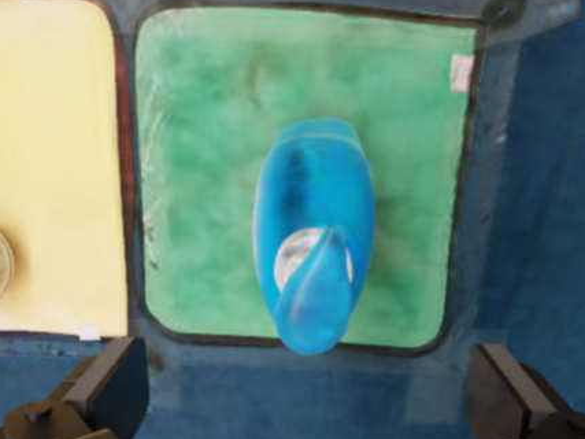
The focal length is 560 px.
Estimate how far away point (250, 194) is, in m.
0.487
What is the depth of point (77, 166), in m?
0.488
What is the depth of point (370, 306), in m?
0.515
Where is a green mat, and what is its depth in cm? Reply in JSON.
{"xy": [222, 91], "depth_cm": 46.4}
